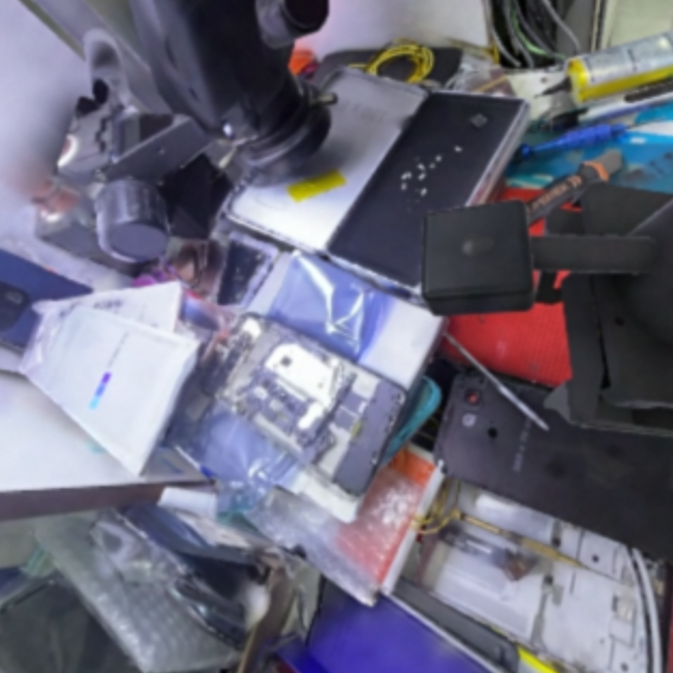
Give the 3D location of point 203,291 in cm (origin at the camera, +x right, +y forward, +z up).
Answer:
(-14.2, 45.6, 6.0)

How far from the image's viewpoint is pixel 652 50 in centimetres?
28.4

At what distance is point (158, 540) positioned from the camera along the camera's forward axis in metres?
0.248

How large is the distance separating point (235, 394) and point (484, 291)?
22.3cm

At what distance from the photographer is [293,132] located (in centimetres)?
30.3

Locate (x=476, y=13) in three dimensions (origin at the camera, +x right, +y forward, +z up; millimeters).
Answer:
(138, 337, 314)

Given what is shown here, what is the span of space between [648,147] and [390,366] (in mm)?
289

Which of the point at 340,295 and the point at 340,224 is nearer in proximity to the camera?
the point at 340,295

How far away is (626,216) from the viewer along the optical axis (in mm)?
166

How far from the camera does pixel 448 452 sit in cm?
28.0

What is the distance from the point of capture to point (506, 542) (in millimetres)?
267

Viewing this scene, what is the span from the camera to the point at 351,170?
0.345 m

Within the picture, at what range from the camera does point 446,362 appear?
315 mm

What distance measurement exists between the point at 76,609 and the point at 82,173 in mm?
281

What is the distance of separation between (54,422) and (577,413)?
409 millimetres

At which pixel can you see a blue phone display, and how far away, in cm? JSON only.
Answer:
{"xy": [364, 650], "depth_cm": 28.1}
